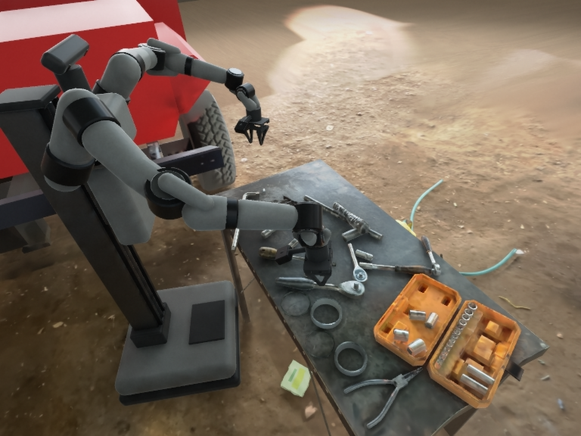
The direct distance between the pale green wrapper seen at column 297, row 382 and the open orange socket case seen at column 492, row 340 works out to 883 mm.
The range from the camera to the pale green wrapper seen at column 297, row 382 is 1437 mm.
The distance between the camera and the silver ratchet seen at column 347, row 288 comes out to 919 mm.
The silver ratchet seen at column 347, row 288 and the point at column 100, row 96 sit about 829 mm from each other.
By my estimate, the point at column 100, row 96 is 882 mm from the camera.
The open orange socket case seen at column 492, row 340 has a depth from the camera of 796 mm.
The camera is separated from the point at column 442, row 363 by 750 mm.
